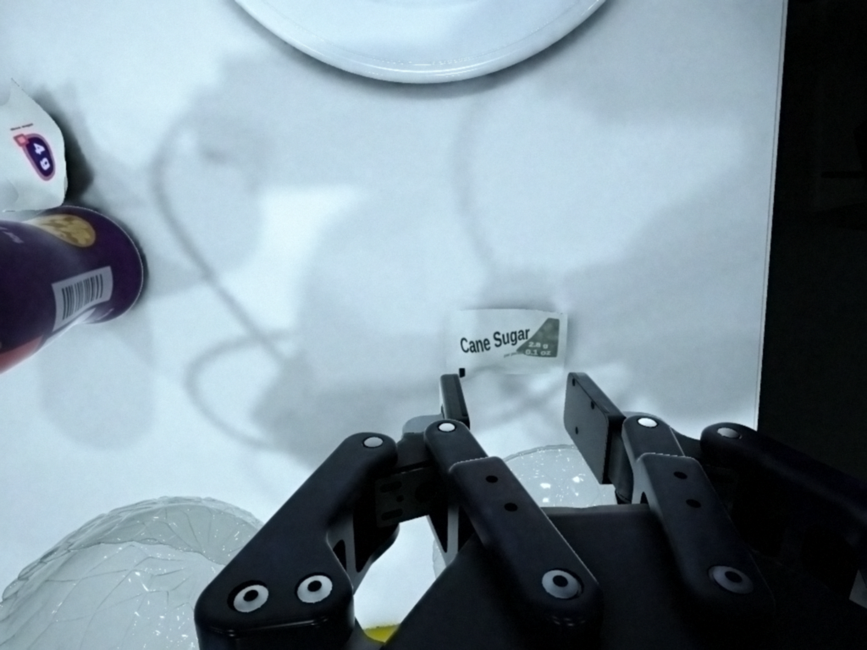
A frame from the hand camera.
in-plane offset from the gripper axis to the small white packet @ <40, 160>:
0.181 m left and 0.082 m up
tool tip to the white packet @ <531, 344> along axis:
0.037 m
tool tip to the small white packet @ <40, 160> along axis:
0.048 m
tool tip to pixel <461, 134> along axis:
0.049 m
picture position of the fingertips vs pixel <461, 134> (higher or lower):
lower
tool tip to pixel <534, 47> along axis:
0.037 m
